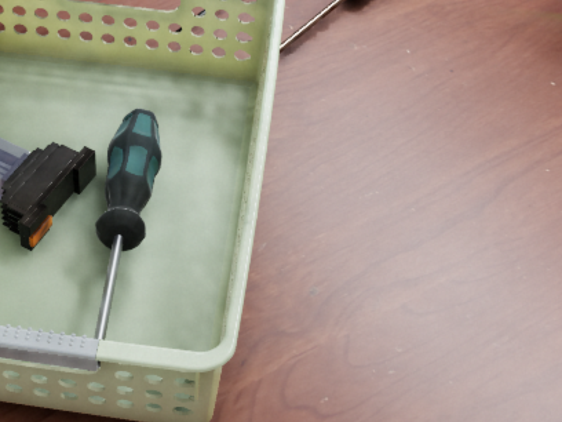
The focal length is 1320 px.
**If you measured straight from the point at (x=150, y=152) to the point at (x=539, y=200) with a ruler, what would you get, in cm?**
24

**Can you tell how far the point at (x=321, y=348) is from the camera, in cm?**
75

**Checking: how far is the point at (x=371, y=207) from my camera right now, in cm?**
81

